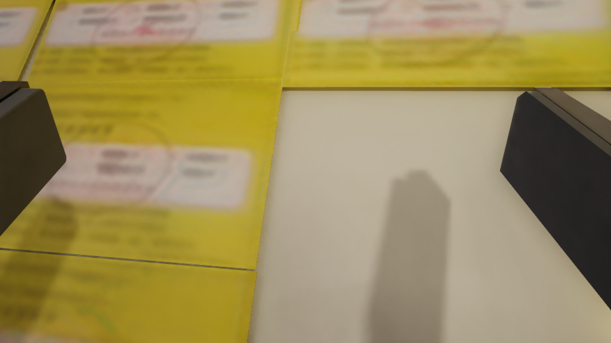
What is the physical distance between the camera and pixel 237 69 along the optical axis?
124mm

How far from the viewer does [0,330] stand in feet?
0.345

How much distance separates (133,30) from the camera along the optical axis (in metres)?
0.137

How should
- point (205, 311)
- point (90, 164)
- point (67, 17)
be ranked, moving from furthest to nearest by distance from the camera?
point (67, 17) > point (90, 164) > point (205, 311)

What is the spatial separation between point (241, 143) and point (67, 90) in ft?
0.211

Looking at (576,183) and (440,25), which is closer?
(576,183)

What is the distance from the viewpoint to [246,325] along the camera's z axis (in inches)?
3.75

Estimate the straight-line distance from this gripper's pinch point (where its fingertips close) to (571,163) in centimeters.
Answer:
4.4

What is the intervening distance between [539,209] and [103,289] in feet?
0.327

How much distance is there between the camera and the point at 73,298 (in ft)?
0.345

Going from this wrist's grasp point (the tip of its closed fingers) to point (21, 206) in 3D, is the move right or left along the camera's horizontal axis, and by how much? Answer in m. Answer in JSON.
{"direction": "left", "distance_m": 0.040}

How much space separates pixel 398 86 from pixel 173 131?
65mm

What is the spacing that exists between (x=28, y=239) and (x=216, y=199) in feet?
0.180

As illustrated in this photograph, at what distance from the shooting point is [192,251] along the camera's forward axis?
104 mm

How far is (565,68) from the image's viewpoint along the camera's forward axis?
106mm

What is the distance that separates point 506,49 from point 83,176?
0.123m

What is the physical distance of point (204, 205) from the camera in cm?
10.9

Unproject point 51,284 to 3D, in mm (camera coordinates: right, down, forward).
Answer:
(-66, 30, 108)

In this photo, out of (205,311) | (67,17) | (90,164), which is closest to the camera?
(205,311)

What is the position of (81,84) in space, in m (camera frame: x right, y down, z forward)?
(-0.072, -0.028, 0.132)

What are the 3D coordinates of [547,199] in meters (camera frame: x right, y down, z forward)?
(0.037, 0.004, 0.064)

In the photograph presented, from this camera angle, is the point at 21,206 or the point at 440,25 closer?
the point at 21,206

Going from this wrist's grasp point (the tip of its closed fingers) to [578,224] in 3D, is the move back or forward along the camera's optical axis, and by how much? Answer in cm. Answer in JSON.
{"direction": "back", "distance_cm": 1.7}

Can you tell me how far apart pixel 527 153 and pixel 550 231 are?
14mm

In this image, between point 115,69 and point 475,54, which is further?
point 115,69

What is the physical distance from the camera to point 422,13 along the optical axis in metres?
0.120

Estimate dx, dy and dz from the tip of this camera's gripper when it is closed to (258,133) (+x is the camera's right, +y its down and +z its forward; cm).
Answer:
(-1.0, -0.3, 4.1)
